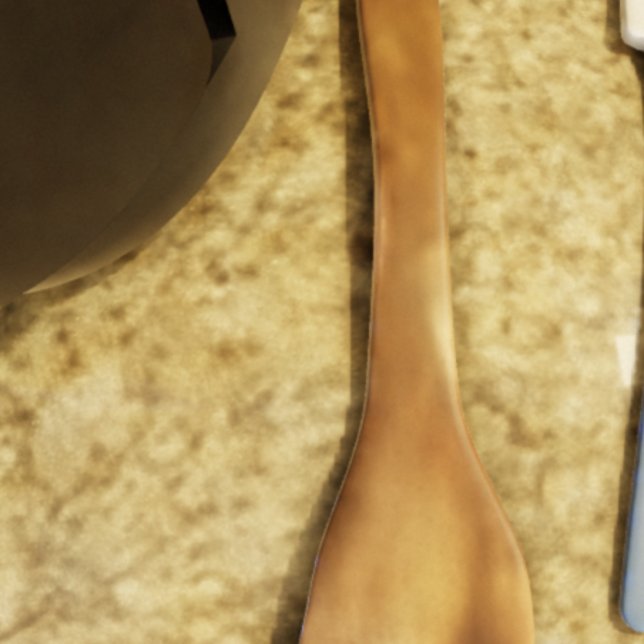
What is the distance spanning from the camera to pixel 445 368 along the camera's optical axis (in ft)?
0.585

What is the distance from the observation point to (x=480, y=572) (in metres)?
0.163

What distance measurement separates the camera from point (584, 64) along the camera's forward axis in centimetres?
20.7

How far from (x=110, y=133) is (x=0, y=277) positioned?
3.8cm

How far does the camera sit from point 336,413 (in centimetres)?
18.7

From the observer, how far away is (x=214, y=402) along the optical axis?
0.622 ft

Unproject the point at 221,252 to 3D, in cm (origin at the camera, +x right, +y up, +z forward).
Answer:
(-2.9, 2.0, 19.9)

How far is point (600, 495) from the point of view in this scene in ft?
0.584

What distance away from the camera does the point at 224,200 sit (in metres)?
0.202

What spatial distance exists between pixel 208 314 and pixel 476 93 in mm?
106

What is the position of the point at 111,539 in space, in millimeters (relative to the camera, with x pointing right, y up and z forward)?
(-60, -60, 183)

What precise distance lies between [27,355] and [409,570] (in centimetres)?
12.7

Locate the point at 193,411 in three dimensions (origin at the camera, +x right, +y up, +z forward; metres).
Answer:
(-0.036, -0.024, 0.189)

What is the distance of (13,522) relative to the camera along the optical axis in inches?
7.31

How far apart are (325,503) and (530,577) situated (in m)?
0.061

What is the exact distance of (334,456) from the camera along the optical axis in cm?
18.5

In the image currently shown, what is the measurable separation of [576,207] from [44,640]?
204mm
